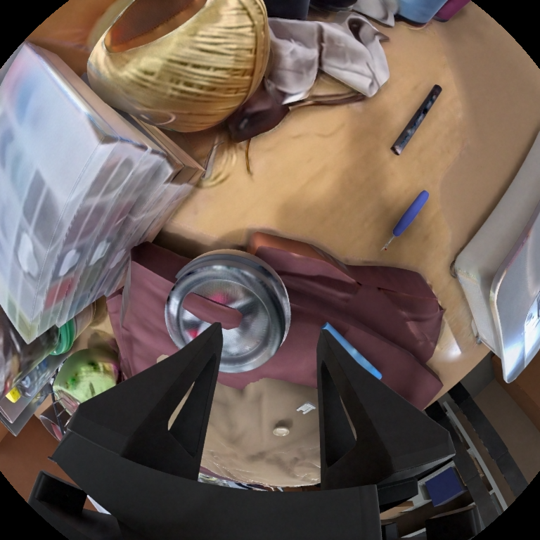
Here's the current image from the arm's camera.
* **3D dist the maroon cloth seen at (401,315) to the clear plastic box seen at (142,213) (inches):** 7.9
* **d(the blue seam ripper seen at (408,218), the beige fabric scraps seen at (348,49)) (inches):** 5.4
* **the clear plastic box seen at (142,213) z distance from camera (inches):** 4.5
